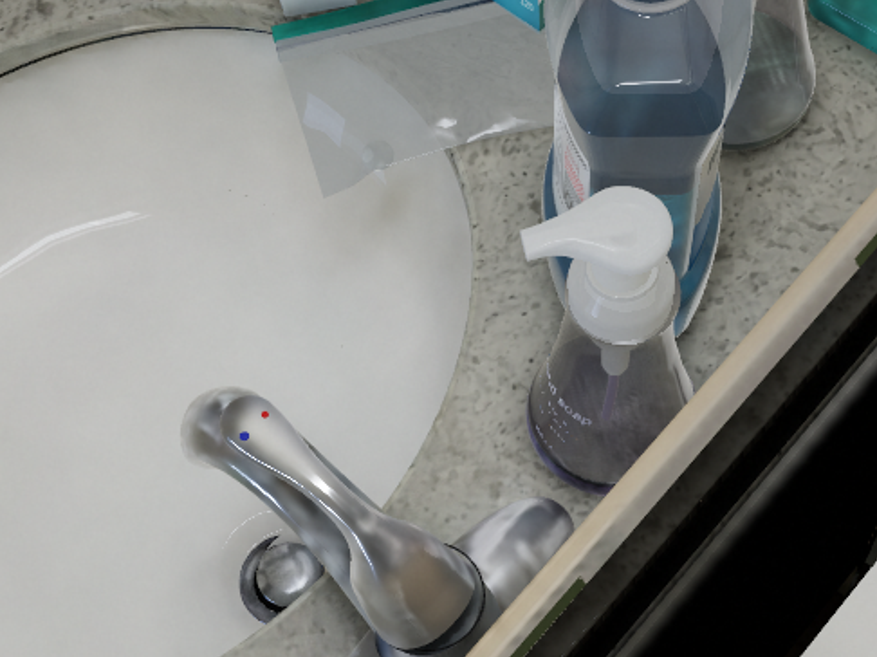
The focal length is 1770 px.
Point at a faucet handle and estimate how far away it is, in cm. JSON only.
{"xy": [417, 583], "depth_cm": 69.8}
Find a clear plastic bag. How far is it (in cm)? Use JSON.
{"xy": [497, 69], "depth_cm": 91.9}
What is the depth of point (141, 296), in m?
1.012
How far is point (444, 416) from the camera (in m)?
0.838
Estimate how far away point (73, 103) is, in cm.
100.2
